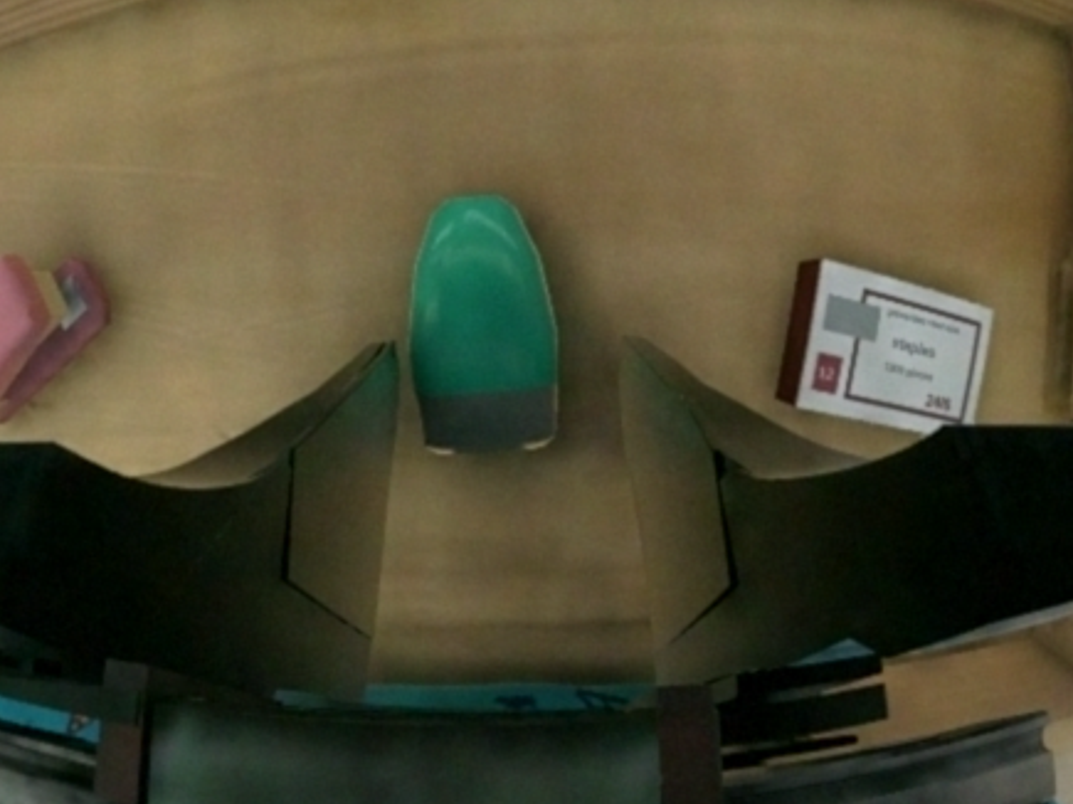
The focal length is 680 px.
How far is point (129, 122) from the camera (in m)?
0.162
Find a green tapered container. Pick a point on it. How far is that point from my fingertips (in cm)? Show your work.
Where the fingertips would meet: at (511, 328), depth ~ 14.2 cm
Green tapered container: at (484, 255), depth ~ 14.3 cm
Ahead = object depth - fingertip depth = 14.3 - 14.2 = 0.1 cm
Right of the fingertips ~ -0.6 cm
Down from the fingertips ~ -1.6 cm
Total distance = sqrt(ahead**2 + right**2 + down**2) = sqrt(0.1**2 + (-0.6)**2 + (-1.6)**2) = 1.7 cm
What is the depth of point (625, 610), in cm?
17.8
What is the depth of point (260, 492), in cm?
7.5
